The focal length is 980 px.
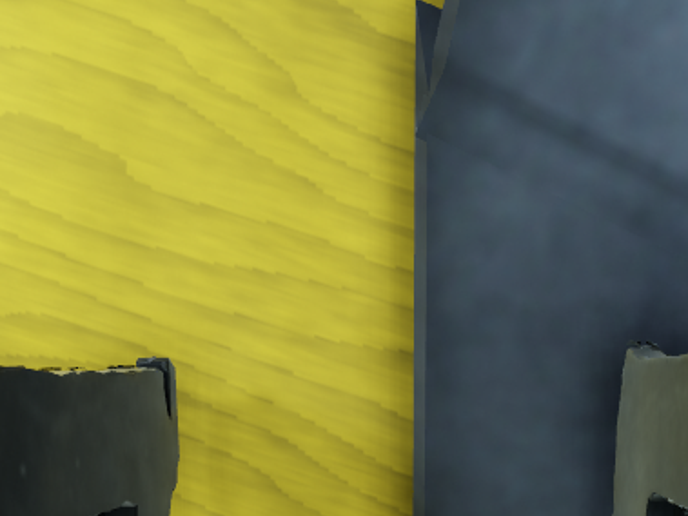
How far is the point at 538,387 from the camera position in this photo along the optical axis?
0.08m

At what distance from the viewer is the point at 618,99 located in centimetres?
7.6

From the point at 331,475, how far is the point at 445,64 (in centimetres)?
4.2

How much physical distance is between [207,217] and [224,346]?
0.01 m

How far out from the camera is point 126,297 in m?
0.10

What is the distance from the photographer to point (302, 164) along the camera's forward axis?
9.2cm

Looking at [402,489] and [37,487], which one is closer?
[37,487]

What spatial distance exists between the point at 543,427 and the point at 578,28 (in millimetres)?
34

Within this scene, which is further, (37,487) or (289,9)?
(289,9)

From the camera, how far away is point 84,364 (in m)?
0.10

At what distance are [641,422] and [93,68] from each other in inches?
2.28

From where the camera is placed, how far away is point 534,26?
75 mm

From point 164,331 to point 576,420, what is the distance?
39 millimetres

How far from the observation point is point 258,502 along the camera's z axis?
3.81 inches

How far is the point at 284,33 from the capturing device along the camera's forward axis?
90 millimetres

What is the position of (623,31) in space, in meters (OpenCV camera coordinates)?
(0.022, -0.018, 0.075)

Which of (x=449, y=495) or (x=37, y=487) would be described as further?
(x=449, y=495)

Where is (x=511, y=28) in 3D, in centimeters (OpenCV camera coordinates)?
(1.3, -1.8, 7.6)

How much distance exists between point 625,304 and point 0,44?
0.06 metres

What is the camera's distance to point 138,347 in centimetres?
9.6

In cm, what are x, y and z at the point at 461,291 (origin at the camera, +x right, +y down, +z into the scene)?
(1.0, 0.3, 8.3)
